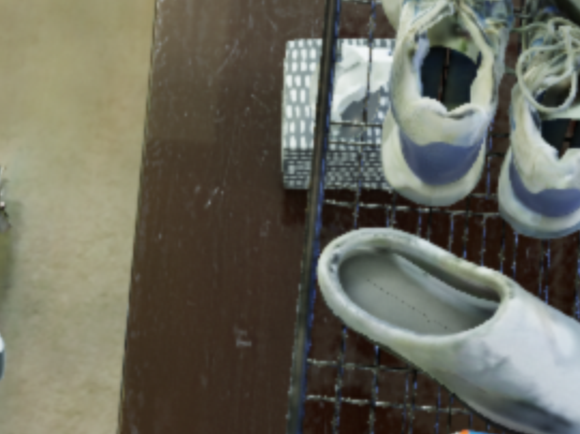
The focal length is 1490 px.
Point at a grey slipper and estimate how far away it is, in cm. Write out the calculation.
Pixel: (501, 325)
Edges: (442, 388), (512, 279)
Size in the image = sqrt((512 - 442)**2 + (388 - 279)**2) = 130 px
True size ~ 10.2 cm
Distance = focal length * true size / size in the image = 1490 * 10.2 / 130 = 116.9 cm
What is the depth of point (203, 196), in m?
1.56
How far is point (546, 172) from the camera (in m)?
1.11
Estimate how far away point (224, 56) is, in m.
1.59
